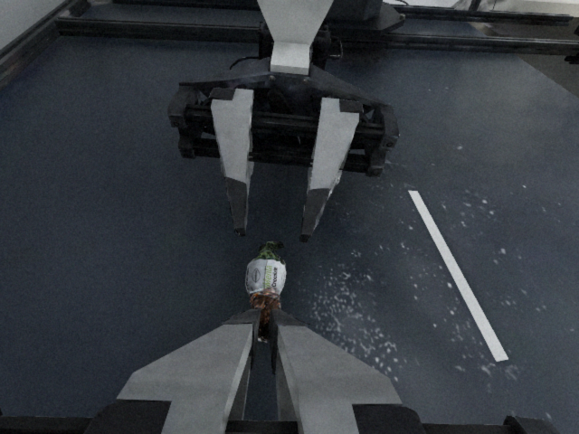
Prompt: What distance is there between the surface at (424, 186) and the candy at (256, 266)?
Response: Approximately 7.7 inches.

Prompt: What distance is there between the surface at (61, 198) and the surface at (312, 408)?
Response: Approximately 10.3 inches.

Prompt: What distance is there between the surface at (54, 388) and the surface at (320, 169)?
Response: Approximately 7.2 inches.

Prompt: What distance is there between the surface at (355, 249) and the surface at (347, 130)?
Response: Approximately 3.5 inches.

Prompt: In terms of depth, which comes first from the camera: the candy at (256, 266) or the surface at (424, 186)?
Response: The candy at (256, 266).

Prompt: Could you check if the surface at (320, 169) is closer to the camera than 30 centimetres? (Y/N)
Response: Y.

